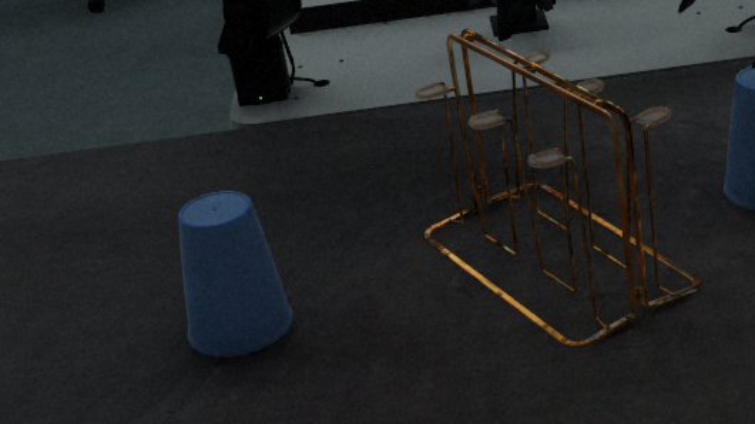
[INFO] the blue cup at [221, 251] est. width: 7 cm
[INFO] depth at the blue cup at [221, 251]: 98 cm
[INFO] the gold wire cup rack at [552, 158] camera distance: 94 cm
[INFO] length (the blue cup at [221, 251]): 13 cm
